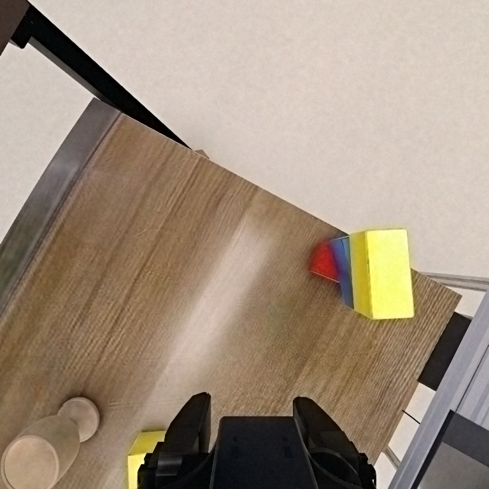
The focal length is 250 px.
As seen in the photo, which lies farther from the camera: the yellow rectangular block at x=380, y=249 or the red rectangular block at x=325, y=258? the red rectangular block
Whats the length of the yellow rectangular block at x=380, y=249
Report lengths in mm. 61 millimeters
